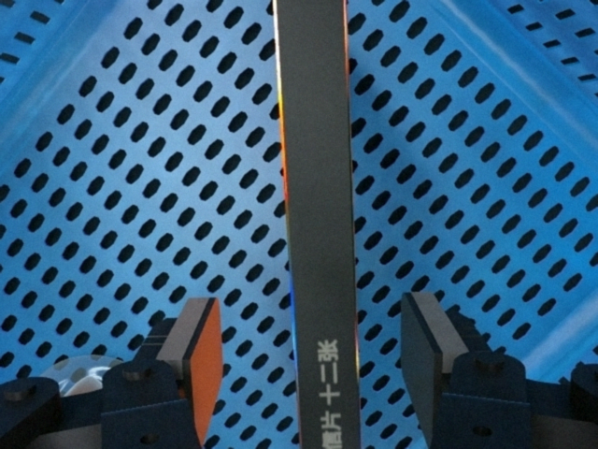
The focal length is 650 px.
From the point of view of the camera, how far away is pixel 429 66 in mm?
204

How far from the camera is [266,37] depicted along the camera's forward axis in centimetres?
20.2

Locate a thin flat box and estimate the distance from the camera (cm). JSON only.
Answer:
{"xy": [310, 266], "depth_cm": 12.0}

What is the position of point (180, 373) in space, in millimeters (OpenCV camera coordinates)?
(-22, 28, 121)

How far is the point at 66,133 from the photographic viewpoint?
0.21 meters

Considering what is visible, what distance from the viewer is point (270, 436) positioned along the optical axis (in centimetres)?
23.5

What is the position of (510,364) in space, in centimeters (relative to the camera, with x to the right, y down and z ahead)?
(3.7, 2.4, 11.2)

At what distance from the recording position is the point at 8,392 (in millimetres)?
104

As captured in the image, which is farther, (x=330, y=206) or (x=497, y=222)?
(x=497, y=222)

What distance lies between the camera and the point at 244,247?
0.22 m

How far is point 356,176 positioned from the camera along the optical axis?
8.36 inches

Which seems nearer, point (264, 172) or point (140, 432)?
point (140, 432)

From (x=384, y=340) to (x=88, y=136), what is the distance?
12.1 centimetres

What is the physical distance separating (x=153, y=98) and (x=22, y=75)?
4.0 centimetres

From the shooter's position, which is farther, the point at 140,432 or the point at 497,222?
the point at 497,222

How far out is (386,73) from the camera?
0.20 metres

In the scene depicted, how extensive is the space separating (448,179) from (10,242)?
0.486 feet

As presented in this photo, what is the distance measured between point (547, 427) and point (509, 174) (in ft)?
0.40

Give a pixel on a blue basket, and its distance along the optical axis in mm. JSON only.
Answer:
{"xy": [34, 76], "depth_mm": 202}
